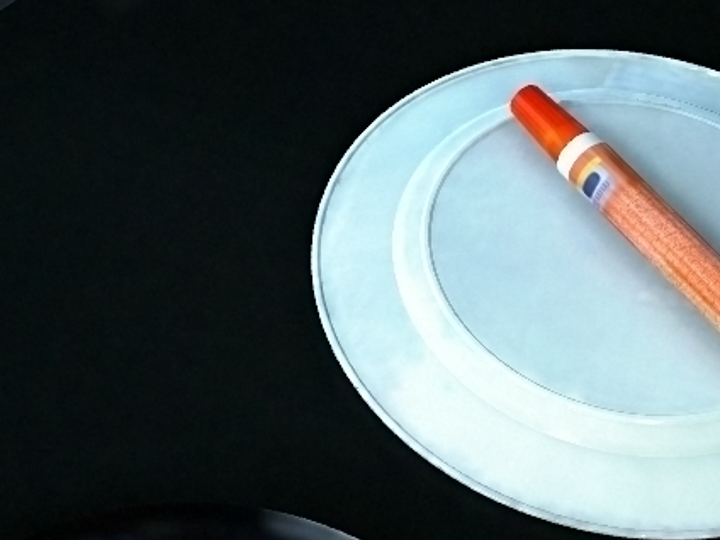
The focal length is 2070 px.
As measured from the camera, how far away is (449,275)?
598mm

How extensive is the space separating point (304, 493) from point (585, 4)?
22.3cm

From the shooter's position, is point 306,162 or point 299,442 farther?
point 306,162

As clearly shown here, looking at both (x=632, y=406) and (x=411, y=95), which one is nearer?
(x=632, y=406)

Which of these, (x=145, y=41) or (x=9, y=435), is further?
(x=145, y=41)

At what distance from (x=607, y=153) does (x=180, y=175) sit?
130 millimetres

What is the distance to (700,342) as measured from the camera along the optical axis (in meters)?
0.589

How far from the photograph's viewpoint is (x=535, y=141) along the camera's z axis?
63.6 centimetres

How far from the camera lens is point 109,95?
2.143ft

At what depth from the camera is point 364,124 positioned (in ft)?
2.143

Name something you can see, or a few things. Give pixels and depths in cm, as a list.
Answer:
- orange marker [641,202]: 60.1 cm

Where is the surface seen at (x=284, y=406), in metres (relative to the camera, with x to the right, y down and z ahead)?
(-0.021, 0.038, 0.579)

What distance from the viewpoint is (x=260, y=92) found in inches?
25.95

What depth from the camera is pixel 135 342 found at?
1.937 ft

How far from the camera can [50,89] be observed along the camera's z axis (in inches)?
25.72

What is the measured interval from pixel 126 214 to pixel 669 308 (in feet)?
0.538

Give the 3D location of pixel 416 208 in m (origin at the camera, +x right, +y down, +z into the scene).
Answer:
(0.017, -0.018, 0.616)

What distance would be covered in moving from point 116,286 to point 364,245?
0.073 m
